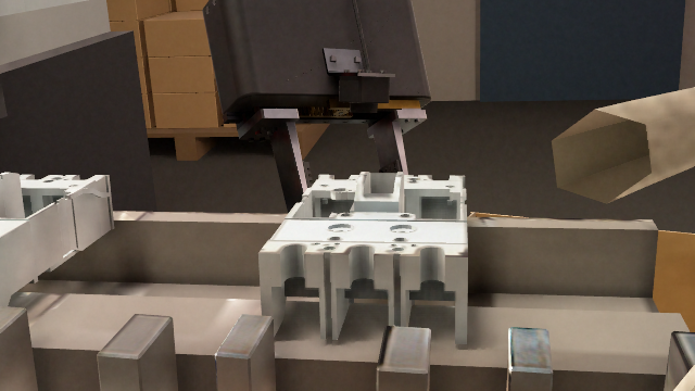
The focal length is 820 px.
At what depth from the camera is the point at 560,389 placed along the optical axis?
0.279 meters

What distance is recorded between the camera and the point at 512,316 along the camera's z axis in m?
0.316

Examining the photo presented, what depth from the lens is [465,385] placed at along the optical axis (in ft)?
0.930

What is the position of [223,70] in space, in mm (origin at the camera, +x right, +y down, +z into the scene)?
(-77, -77, 503)

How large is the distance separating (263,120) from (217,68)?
5.1 centimetres

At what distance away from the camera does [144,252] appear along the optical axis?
43.4cm

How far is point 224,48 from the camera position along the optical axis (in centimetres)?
50.0

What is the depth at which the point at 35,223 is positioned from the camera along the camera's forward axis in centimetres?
34.9

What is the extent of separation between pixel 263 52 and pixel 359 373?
0.856 ft

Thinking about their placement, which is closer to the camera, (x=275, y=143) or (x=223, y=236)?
(x=223, y=236)

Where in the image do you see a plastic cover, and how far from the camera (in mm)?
(379, 247), 298 mm

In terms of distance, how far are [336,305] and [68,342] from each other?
0.103 meters

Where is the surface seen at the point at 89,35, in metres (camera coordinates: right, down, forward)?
(-0.654, -0.406, 2.070)

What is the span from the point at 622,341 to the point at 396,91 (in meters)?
0.281

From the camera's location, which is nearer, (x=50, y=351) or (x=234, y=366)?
(x=234, y=366)

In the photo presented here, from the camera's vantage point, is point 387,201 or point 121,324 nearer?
point 121,324

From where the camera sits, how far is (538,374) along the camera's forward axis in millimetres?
239

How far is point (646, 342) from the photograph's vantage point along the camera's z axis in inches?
11.52
